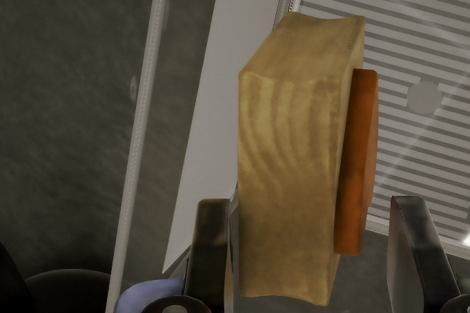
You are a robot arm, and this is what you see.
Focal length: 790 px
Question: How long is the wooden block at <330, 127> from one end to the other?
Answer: Approx. 2.6 inches

